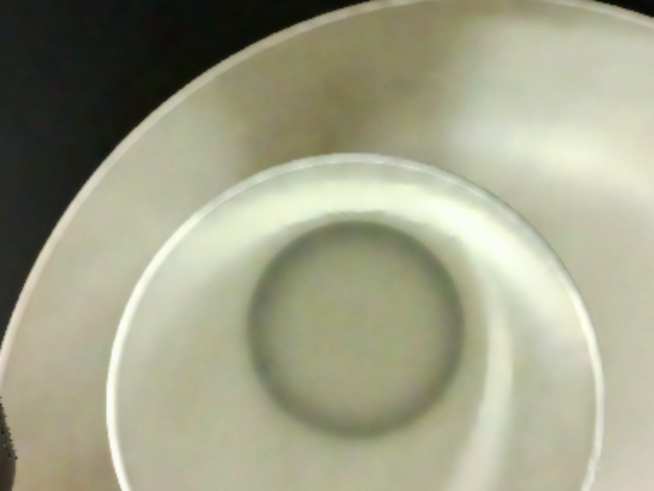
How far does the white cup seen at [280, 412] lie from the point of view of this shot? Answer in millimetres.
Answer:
204
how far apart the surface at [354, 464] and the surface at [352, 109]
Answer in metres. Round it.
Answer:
0.08
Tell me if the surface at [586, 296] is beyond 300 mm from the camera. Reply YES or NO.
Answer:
NO
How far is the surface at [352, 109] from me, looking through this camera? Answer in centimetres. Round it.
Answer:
20
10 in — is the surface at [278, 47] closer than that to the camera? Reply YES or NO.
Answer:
YES
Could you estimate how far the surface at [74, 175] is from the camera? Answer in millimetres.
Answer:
216
